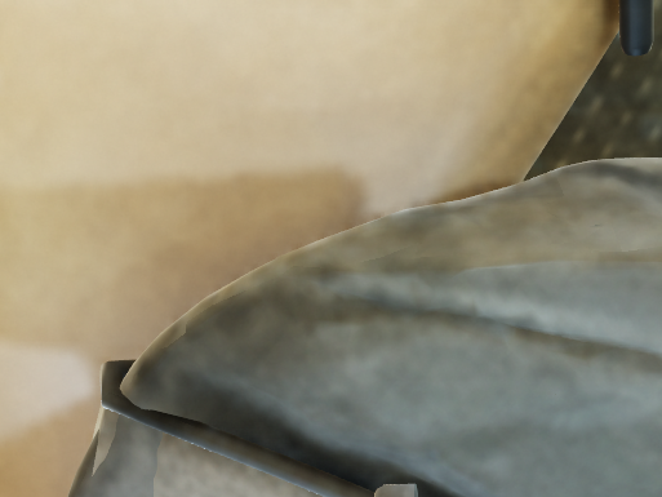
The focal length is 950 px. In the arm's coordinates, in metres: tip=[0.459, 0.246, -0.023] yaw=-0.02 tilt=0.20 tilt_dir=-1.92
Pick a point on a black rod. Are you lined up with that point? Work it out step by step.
Black rod: at (635, 25)
Going straight down, the gripper lands at: (625, 338)
Error right in the image ≈ 0.012 m
Error up in the image ≈ 0.055 m
Image right, in the arm's axes = (cos(yaw), sin(yaw)) = (cos(-0.02), sin(-0.02)) = (1.000, -0.020)
Image up, in the arm's axes = (-sin(yaw), cos(yaw)) = (0.020, 1.000)
Move = error right · image right + error up · image up = 0.012 · (1.000, -0.020) + 0.055 · (0.020, 1.000) = (0.013, 0.055) m
Goal = tip + move = (0.459, 0.246) + (0.013, 0.055) = (0.472, 0.301) m
Length of the move = √(0.013² + 0.055²) = 0.057 m
Lined up (within 0.02 m)? 0.057 ≥ 0.02, so no
